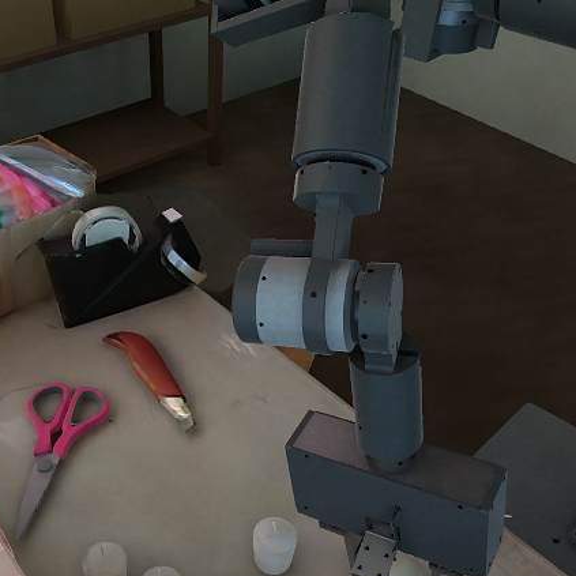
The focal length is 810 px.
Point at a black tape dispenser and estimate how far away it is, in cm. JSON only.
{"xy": [149, 275], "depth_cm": 101.2}
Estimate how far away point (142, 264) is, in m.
1.003
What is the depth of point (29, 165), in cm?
96.4
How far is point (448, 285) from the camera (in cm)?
226.8
